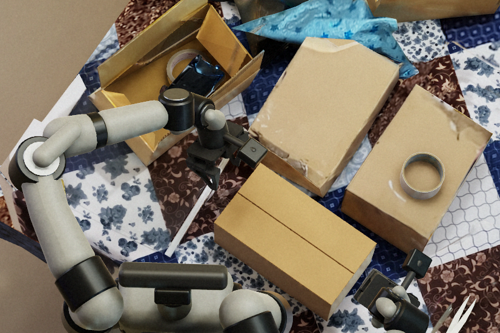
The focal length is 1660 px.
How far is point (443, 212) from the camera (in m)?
3.234
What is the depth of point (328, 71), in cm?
332.5
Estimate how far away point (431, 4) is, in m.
3.406
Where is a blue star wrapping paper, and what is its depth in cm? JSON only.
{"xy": [284, 25], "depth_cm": 337.0}
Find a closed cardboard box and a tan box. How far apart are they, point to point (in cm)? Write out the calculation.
Closed cardboard box: at (324, 250), depth: about 319.4 cm
Tan box: at (389, 215), depth: about 322.9 cm
Gap in the image plane: about 14.4 cm
Depth gap = 322.9 - 319.4 = 3.5 cm
Distance = sqrt(gap in the image plane^2 + depth gap^2) = sqrt(14.4^2 + 3.5^2) = 14.8 cm
